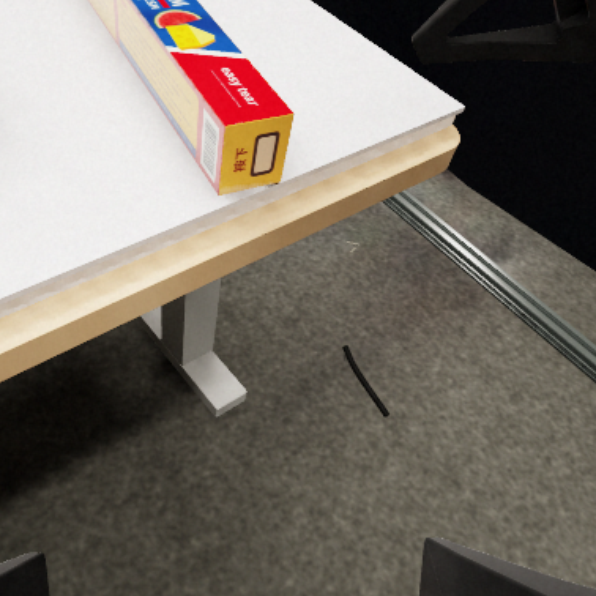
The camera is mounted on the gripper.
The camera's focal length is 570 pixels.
larger camera distance the surface at (257,571) or the surface at (202,442): surface at (202,442)
the surface at (495,393) vs the surface at (551,565) farther: surface at (495,393)
the surface at (207,331) distance from the surface at (257,571) (cm): 42
Euclidean the surface at (563,448)–the surface at (495,393) (cm): 16
farther of the surface at (489,264) and the surface at (207,331): surface at (489,264)
camera depth of the surface at (563,448) (cm): 112
